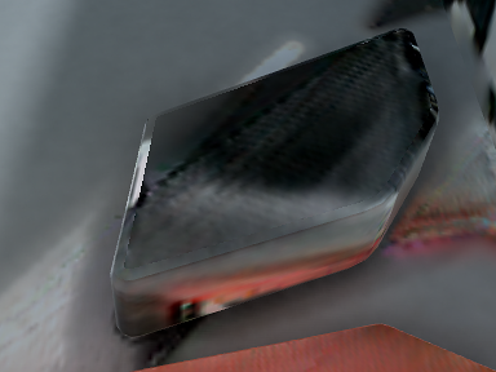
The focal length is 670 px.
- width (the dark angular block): 0.055 m
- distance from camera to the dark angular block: 0.148 m
